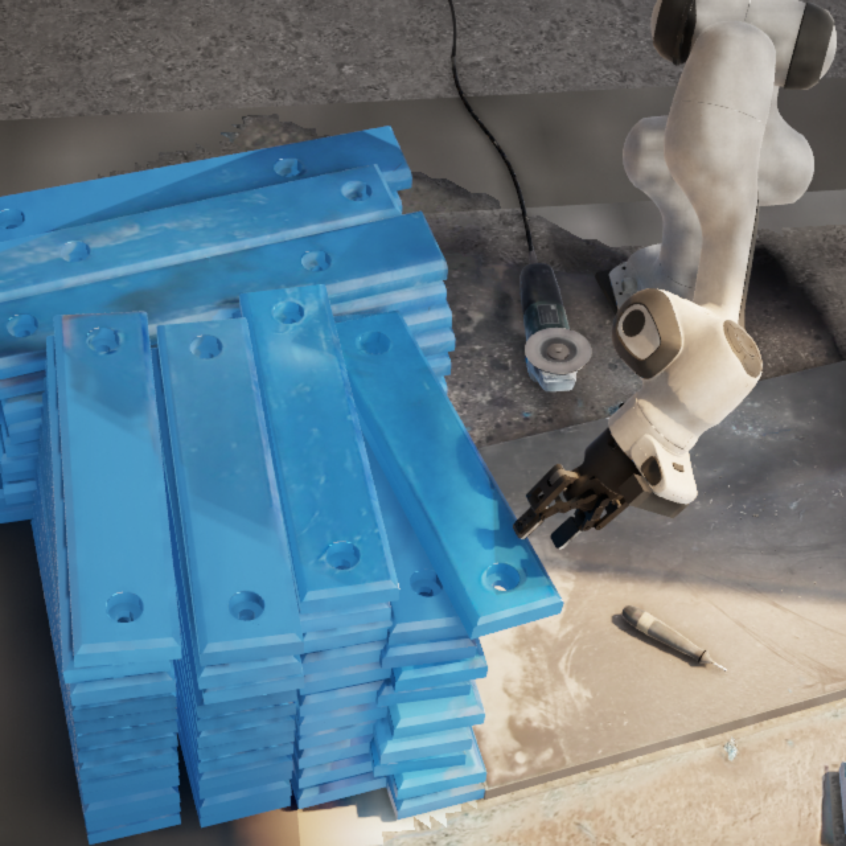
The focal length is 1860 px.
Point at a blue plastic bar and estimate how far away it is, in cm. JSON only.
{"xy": [469, 536], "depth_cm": 217.7}
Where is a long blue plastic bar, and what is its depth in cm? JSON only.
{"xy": [332, 209], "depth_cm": 251.5}
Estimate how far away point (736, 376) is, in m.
2.031
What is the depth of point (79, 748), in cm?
208.2
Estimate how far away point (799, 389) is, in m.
2.723
